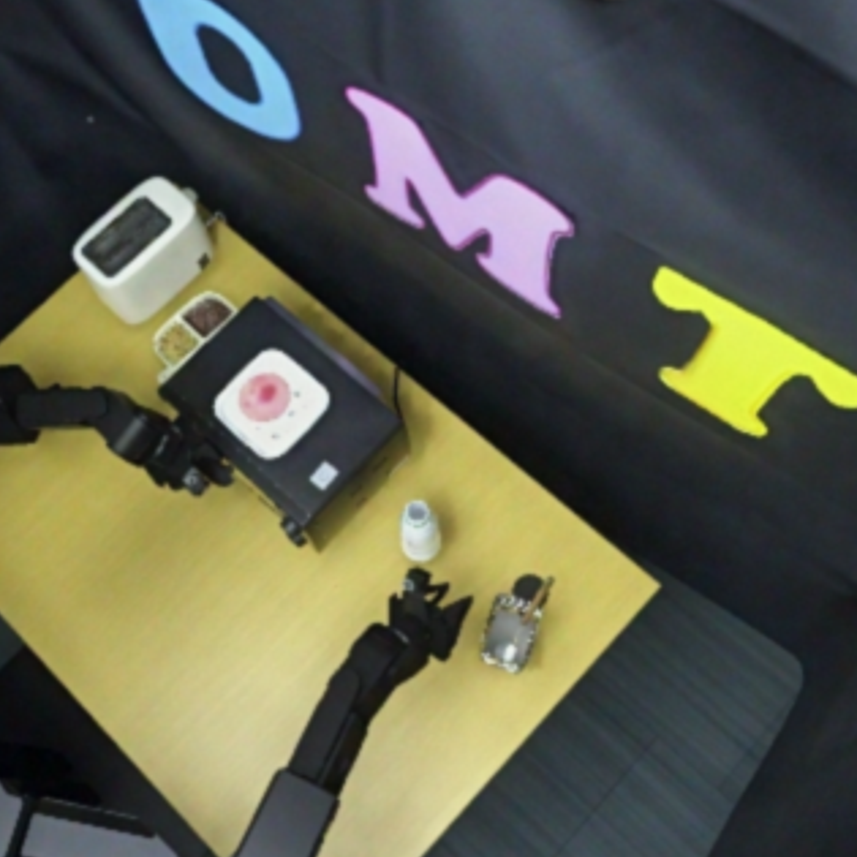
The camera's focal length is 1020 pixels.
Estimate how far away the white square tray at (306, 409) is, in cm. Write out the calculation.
Actual size ≈ 14.5 cm
Opposite edges: (239, 436), (304, 371)
Size in pixels = √((304 − 239)² + (436 − 371)²) = 92 px
Distance = focal length × actual size / size in pixels = 1020 × 14.5 / 92 = 160.8 cm
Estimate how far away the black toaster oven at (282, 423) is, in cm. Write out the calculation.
Actual size ≈ 37.3 cm
Opposite edges: (200, 348), (369, 502)
Size in pixels = √((369 − 200)² + (502 − 348)²) = 229 px
Distance = focal length × actual size / size in pixels = 1020 × 37.3 / 229 = 166.1 cm
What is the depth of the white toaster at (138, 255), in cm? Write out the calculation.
Actual size ≈ 23.3 cm
Opposite edges: (96, 293), (195, 205)
Size in pixels = √((195 − 96)² + (293 − 205)²) = 132 px
Distance = focal length × actual size / size in pixels = 1020 × 23.3 / 132 = 180.0 cm
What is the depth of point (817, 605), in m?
1.946
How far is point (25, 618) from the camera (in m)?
1.754
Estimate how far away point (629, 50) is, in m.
0.957
